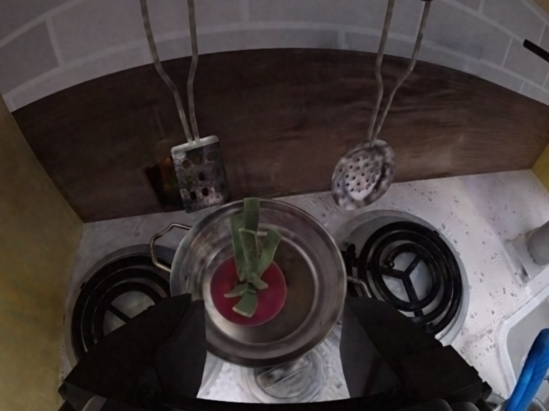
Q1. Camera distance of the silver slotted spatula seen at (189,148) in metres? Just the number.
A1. 0.12

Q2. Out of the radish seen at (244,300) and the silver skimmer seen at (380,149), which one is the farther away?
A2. silver skimmer

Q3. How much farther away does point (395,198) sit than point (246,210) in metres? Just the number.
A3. 0.12

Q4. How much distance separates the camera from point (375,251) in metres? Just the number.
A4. 0.17

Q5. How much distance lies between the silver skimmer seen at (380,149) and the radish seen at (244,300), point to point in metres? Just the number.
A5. 0.11

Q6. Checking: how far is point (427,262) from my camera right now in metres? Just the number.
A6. 0.17

